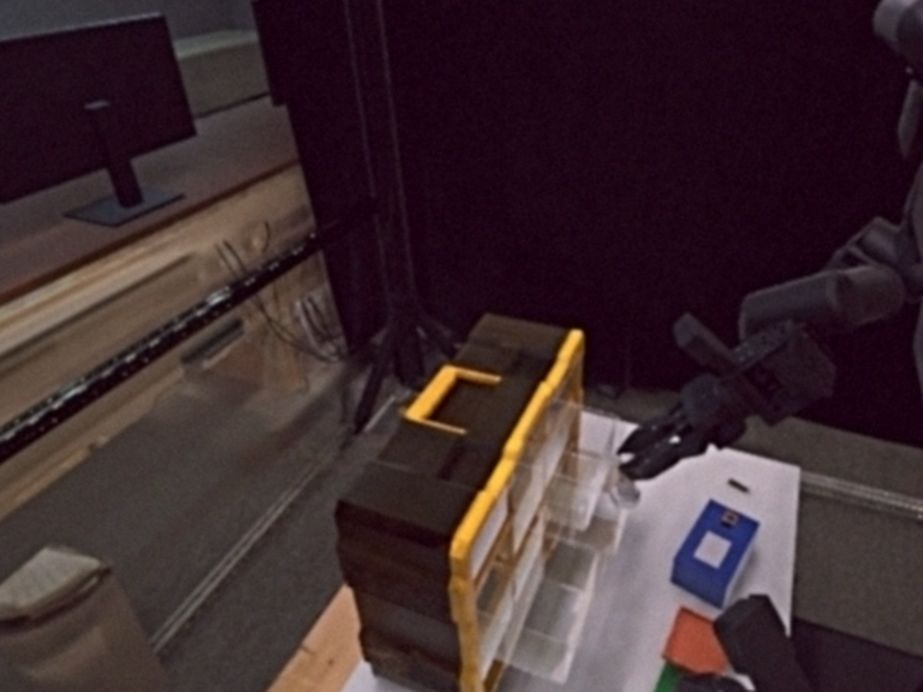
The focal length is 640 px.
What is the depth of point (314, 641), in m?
0.87
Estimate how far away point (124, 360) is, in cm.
124.6
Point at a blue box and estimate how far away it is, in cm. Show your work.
Pixel: (720, 557)
Edges: (692, 594), (734, 510)
Apparent size = √((734 − 692)² + (594 − 510)²) = 94 px
Physical size ≈ 13.8 cm
Distance = focal length × physical size ÷ apparent size = 640 × 13.8 ÷ 94 = 94.0 cm
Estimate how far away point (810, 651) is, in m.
1.19
